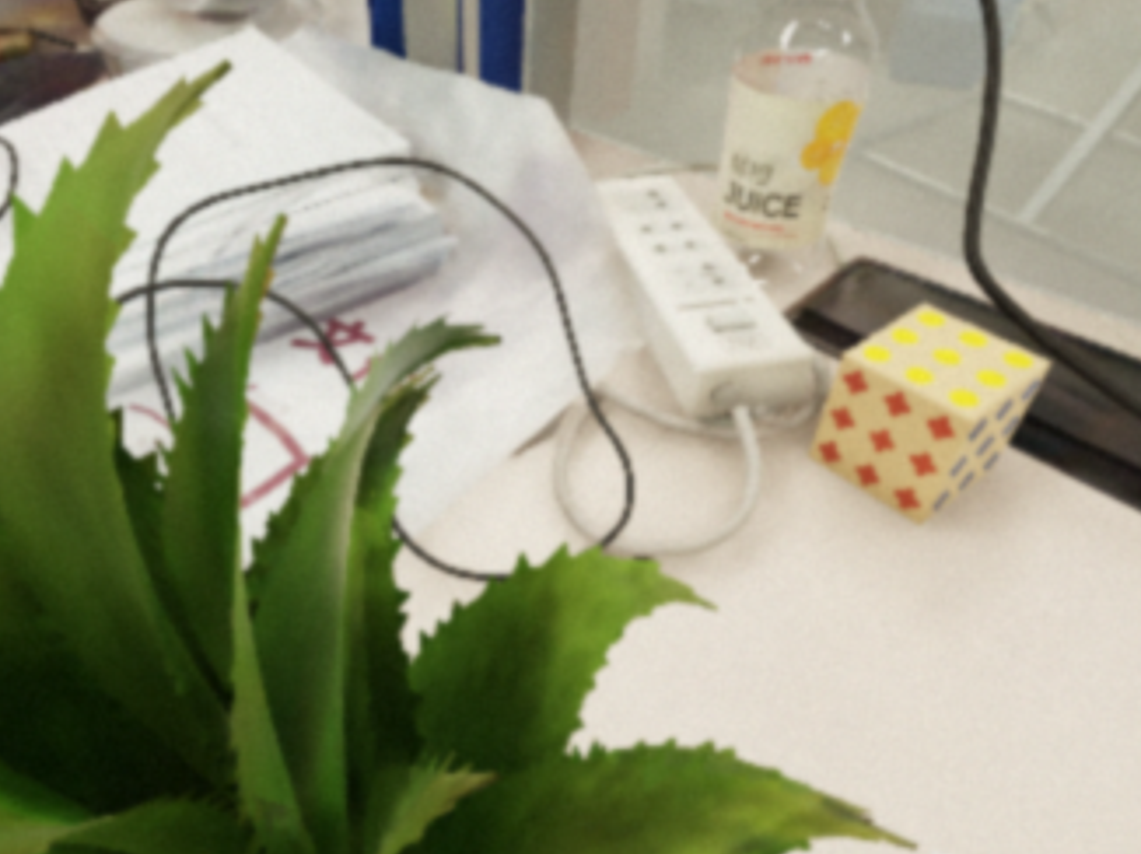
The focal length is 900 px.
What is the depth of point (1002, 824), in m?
0.292
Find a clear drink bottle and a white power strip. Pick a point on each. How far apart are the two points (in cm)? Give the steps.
Clear drink bottle: pixel (775, 232), depth ~ 47.1 cm
White power strip: pixel (684, 278), depth ~ 43.6 cm
Difference in the image plane ~ 6.6 cm
Depth difference = 47.1 - 43.6 = 3.5 cm
Total distance = sqrt(difference in the image plane**2 + depth difference**2) = sqrt(6.6**2 + 3.5**2) = 7.5 cm
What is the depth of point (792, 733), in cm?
31.6
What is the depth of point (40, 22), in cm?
83.6
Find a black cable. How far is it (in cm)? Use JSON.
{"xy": [985, 281], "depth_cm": 39.3}
